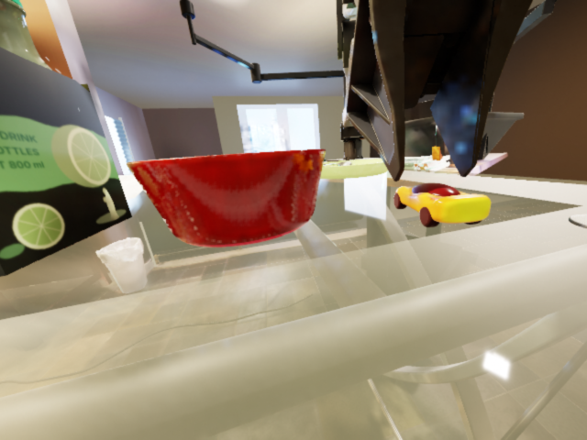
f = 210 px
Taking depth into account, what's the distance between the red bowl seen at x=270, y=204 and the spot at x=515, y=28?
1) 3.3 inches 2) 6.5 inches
2) 6.5 inches
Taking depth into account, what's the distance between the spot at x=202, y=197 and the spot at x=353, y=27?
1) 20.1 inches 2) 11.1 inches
1) 20.1 inches
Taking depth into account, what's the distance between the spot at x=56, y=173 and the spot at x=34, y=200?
0.9 inches
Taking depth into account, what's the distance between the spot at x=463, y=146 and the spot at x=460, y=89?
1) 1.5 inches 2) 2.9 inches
1) 1.5 inches
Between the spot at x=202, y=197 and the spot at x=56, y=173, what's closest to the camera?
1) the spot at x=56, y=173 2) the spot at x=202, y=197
2) the spot at x=202, y=197
